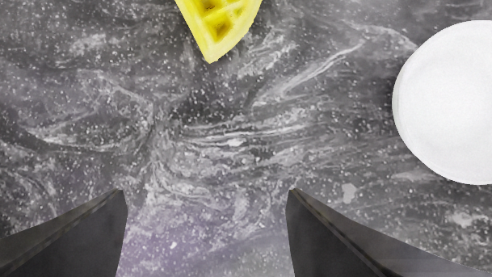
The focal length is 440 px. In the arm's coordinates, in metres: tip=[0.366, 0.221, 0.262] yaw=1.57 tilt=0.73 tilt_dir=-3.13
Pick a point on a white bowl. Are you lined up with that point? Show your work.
White bowl: at (462, 105)
Where the gripper would land if lowered straight down: (218, 136)
Offset right in the picture ≈ 0.200 m
Offset up in the picture ≈ 0.025 m
Picture right, in the arm's axes = (cos(yaw), sin(yaw)) = (cos(1.57), sin(1.57)) = (0.001, 1.000)
Picture up, in the arm's axes = (-sin(yaw), cos(yaw)) = (-1.000, 0.001)
Move = offset right × picture right + offset up × picture up = 0.200 × (0.001, 1.000) + 0.025 × (-1.000, 0.001) = (-0.025, 0.200) m
New position = tip + move = (0.366, 0.221) + (-0.025, 0.200) = (0.341, 0.421) m
Length of the move = √((-0.025)² + 0.200²) = 0.202 m
Lined up (within 0.02 m)? 0.202 ≥ 0.02, so no
